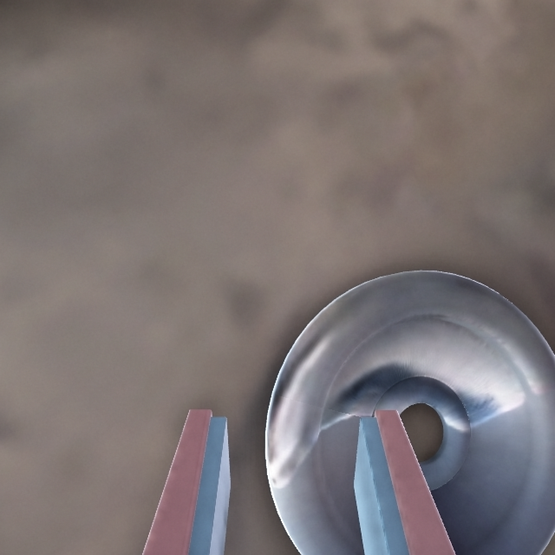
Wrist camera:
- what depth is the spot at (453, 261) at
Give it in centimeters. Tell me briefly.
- 14.9 centimeters or so.
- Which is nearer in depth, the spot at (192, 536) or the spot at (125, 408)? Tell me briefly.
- The spot at (192, 536) is closer to the camera.
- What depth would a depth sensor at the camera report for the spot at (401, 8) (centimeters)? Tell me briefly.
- It's roughly 15.3 centimeters from the lens.
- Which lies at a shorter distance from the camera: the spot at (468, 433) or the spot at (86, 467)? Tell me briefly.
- The spot at (86, 467).
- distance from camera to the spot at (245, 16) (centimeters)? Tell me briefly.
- It's roughly 14.1 centimeters from the lens.
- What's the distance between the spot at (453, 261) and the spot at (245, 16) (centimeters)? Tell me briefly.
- The distance is about 8.9 centimeters.
